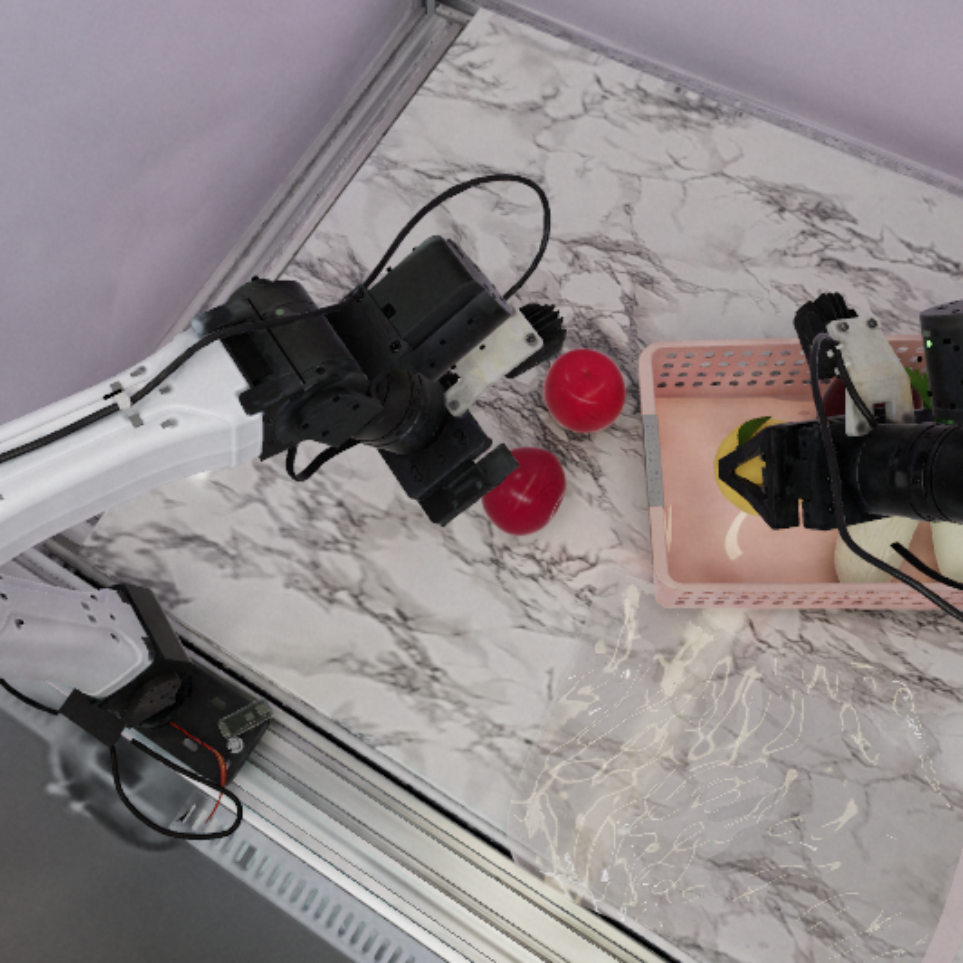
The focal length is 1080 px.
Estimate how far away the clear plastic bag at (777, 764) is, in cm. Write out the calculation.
Real size ≈ 24.6 cm
Opposite edges: (704, 946), (823, 653)
Size in the image = √((823 − 704)² + (946 − 653)²) = 316 px
Distance from the camera = focal length × real size / size in the image = 1080 × 24.6 / 316 = 84.1 cm
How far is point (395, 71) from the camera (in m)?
1.155
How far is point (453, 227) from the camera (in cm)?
103.2
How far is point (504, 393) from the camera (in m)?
0.965
